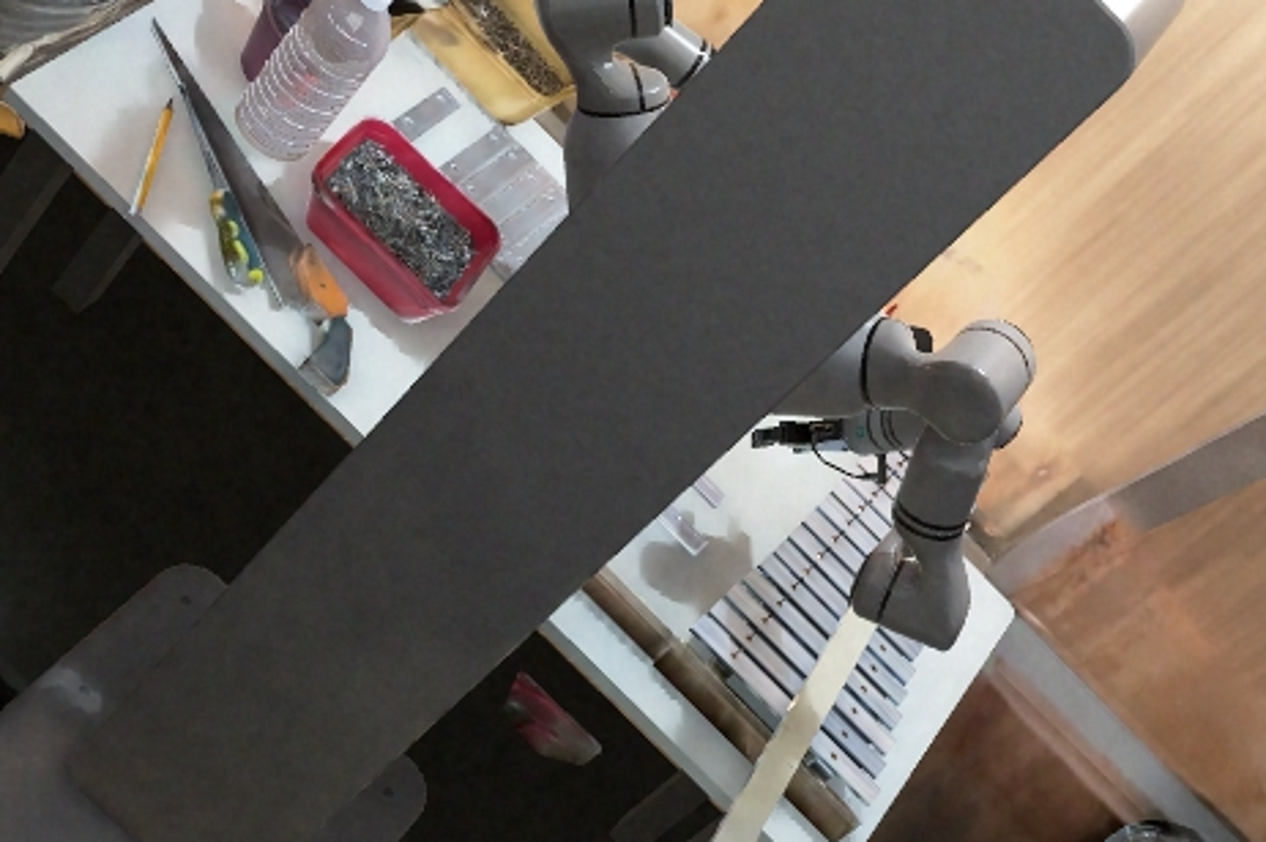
[request] Grasp planning: width of the large clear water bottle near column 285, row 116, in meters?
[reply] 0.09 metres.
[request] What is the Euclidean distance between the large clear water bottle near column 285, row 116 and the long pale wooden slat near column 797, row 739, in meters?
[reply] 0.83 metres.
[request] If I'm looking through this camera, how far away is the loose metal bar near column 482, row 148, in meters?
[reply] 2.81 metres.
[request] need distance the loose metal bar near column 482, row 148 to the orange handled hand saw near column 283, row 250
(Unit: meters)
[reply] 0.37 metres.
